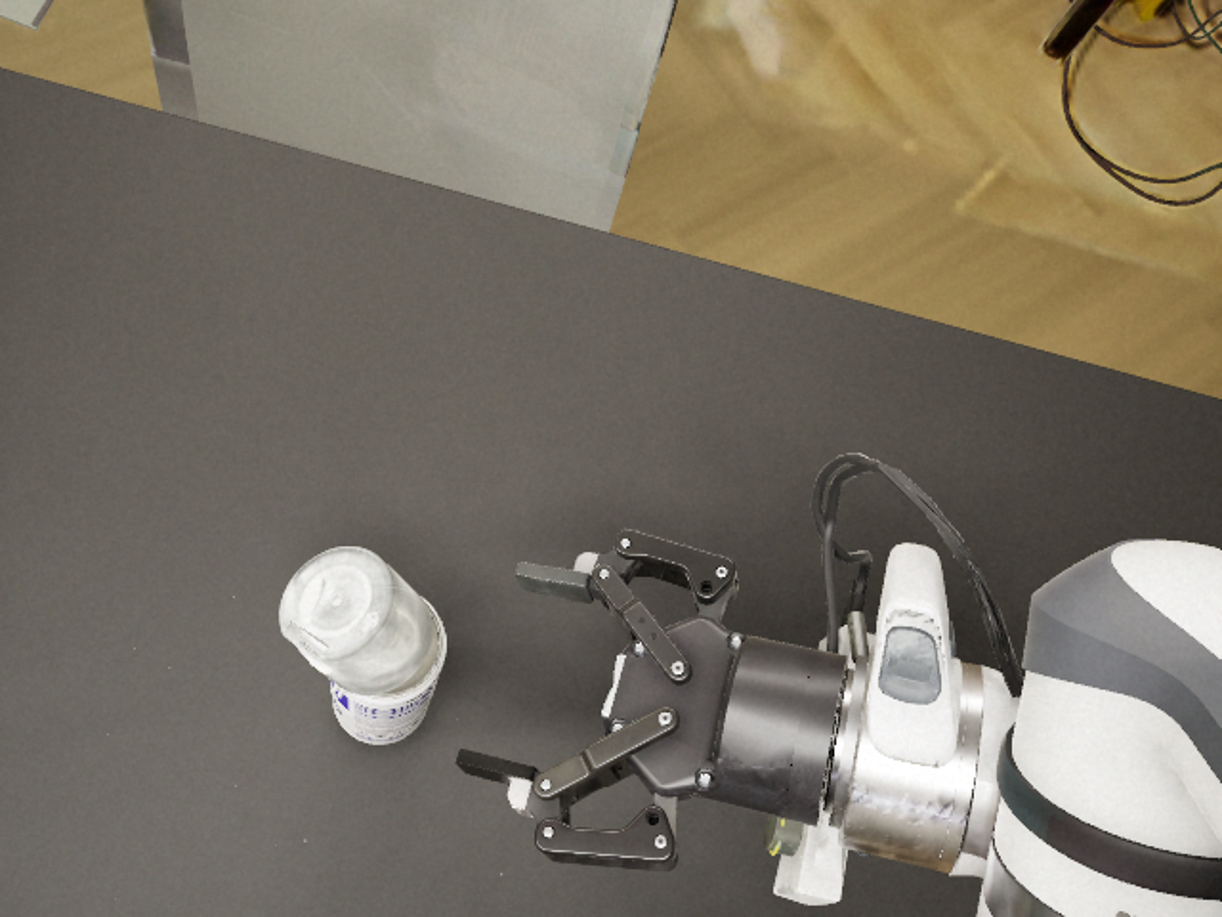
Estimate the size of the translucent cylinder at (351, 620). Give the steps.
True size ≈ 7.5 cm
Edge pixels: (299, 568), (409, 677)
Size in the image = √((409 − 299)² + (677 − 568)²) = 155 px
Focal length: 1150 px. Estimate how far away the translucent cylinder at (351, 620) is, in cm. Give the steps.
Depth = focal length × true size ÷ size in the image = 1150 × 7.5 ÷ 155 = 55.6 cm
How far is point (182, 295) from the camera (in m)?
0.801
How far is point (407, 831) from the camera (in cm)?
70.4
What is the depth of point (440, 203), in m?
0.869
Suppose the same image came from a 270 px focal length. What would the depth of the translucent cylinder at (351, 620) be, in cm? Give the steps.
Depth = focal length × true size ÷ size in the image = 270 × 7.5 ÷ 155 = 13.1 cm
